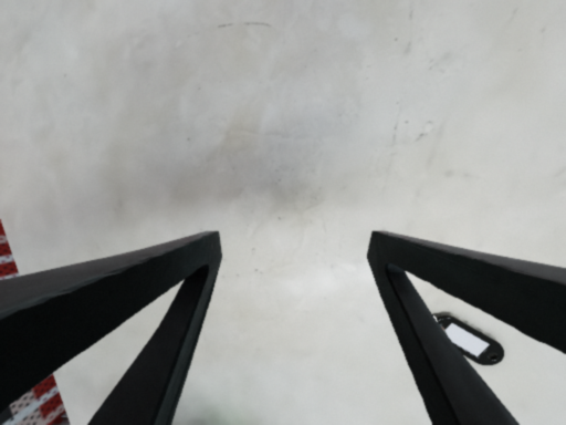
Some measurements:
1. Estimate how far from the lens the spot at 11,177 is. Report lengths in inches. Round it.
9 in
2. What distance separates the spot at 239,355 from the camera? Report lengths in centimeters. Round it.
18 cm
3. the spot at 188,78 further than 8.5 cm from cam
yes
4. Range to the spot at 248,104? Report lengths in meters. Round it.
0.15 m
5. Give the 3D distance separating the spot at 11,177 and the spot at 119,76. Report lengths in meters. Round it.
0.21 m
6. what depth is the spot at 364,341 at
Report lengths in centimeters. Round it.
15 cm
